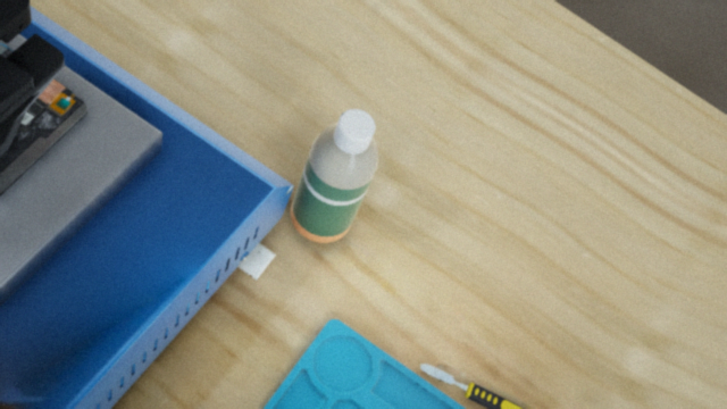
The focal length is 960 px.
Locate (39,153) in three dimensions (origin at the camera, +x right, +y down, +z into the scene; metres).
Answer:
(-0.189, -0.029, 0.559)

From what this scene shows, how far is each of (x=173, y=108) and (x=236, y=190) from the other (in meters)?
0.09

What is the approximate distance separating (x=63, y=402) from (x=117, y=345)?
4.3 centimetres

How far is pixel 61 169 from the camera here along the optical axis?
561mm

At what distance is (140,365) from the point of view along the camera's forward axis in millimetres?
600

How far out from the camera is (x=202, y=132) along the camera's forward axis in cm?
63.4

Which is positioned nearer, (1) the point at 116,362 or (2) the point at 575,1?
(1) the point at 116,362

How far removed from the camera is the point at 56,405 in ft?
1.71

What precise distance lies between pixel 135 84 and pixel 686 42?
1011 mm

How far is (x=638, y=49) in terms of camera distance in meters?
1.48

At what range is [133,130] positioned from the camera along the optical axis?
0.58 metres

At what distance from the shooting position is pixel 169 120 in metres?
0.62

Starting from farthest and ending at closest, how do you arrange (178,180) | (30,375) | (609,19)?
(609,19) > (178,180) > (30,375)

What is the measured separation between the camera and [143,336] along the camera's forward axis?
55.8 cm

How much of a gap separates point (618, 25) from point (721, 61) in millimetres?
161

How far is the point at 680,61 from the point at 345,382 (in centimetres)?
99.3

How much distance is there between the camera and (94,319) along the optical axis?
54.8 cm

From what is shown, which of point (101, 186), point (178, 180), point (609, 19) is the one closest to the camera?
point (101, 186)

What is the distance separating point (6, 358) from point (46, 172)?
109 mm

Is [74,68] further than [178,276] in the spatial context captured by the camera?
Yes

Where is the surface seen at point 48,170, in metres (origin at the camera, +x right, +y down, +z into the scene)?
(-0.184, -0.020, 0.559)

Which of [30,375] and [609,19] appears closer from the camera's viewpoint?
[30,375]

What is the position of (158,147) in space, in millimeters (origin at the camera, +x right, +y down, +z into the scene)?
(-127, -36, 595)
